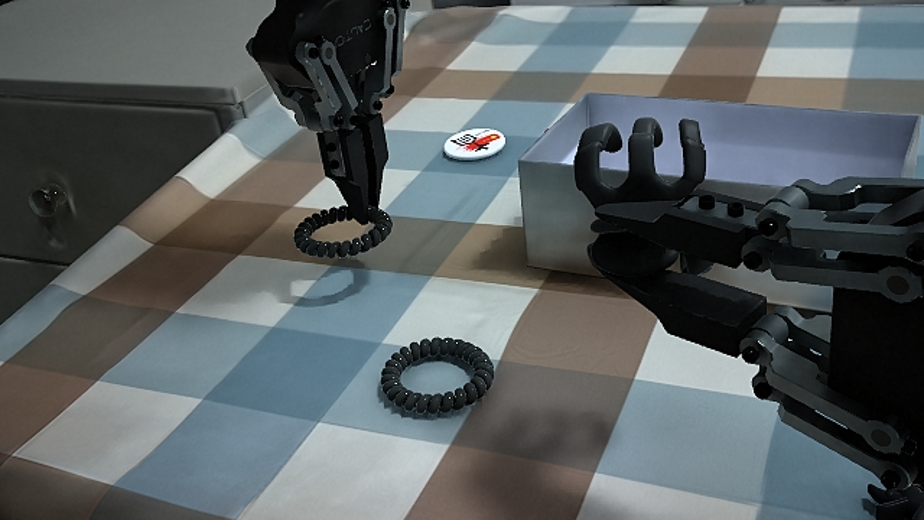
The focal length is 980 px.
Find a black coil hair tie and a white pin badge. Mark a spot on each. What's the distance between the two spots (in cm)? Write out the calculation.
Black coil hair tie: at (342, 252), depth ~ 51.8 cm
White pin badge: at (471, 150), depth ~ 68.1 cm
Offset in the image plane ~ 10.0 cm
Depth offset = 68.1 - 51.8 = 16.3 cm
Distance = sqrt(offset in the image plane**2 + depth offset**2) = sqrt(10.0**2 + 16.3**2) = 19.1 cm
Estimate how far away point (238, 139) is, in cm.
72.5
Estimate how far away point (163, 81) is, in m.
0.762
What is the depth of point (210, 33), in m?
0.860
